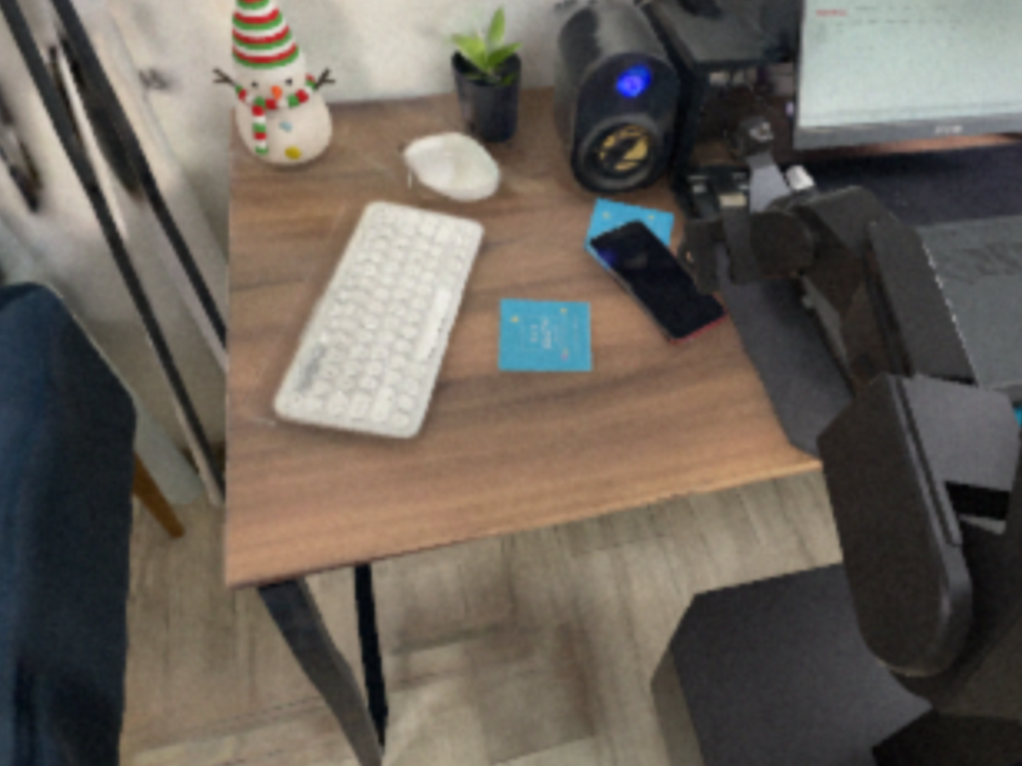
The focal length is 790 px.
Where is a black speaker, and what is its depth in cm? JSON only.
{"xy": [608, 38], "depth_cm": 81.3}
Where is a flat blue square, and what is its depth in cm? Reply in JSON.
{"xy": [569, 326], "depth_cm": 79.6}
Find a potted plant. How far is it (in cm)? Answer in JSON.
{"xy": [496, 61], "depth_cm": 91.2}
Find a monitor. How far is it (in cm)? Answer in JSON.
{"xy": [1013, 4], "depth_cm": 88.2}
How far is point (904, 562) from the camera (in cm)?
42.4
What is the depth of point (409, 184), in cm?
89.0
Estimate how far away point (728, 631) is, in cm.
116.0
